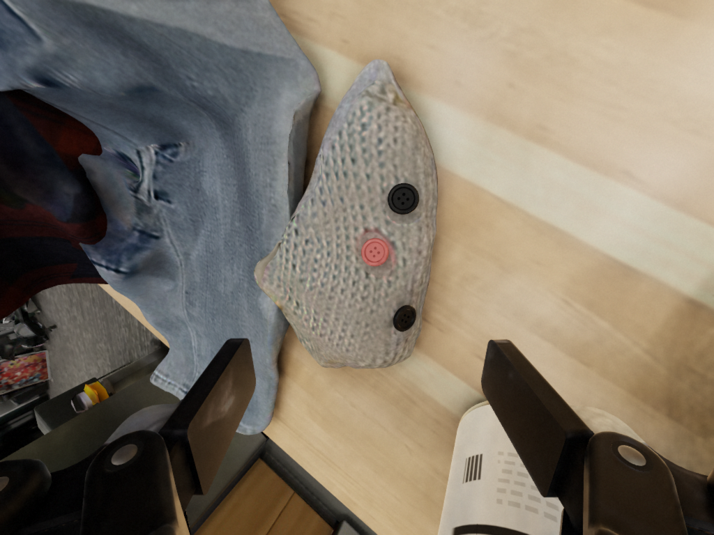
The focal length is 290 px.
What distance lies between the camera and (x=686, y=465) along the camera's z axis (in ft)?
0.47

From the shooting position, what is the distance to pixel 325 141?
147mm

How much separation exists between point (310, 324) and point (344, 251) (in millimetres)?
57

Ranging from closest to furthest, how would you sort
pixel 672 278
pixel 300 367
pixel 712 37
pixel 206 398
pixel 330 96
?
pixel 206 398 → pixel 712 37 → pixel 672 278 → pixel 330 96 → pixel 300 367

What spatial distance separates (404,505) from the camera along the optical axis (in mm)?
241

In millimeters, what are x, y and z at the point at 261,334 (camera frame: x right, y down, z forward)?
(-70, 49, 211)

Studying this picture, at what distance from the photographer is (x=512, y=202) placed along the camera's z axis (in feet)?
0.46

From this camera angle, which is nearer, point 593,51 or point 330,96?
point 593,51

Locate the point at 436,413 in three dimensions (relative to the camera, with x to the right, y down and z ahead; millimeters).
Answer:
(55, 101, 199)

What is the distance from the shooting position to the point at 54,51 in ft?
0.41

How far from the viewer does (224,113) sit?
163 millimetres

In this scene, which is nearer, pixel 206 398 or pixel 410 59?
pixel 206 398

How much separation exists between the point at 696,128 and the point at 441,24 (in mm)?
110

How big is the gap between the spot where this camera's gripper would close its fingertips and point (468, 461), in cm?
9.0

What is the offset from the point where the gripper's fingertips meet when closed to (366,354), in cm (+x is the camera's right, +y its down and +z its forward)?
(0.2, 2.2, 5.5)

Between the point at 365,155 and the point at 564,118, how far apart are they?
0.09 meters

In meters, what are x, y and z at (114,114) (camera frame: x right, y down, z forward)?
(-0.133, -0.084, 0.156)

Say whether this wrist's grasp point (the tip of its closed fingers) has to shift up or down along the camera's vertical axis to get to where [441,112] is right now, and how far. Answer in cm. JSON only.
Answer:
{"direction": "up", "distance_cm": 10.7}

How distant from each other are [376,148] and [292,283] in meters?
0.10

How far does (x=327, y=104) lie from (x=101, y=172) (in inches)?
5.83

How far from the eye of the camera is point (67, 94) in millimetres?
139

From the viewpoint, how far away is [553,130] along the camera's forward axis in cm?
12.6

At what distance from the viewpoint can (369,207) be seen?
14.5 centimetres

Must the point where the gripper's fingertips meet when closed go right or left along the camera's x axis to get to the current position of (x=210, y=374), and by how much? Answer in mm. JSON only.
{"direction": "left", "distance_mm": 44}

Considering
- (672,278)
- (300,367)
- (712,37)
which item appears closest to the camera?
(712,37)
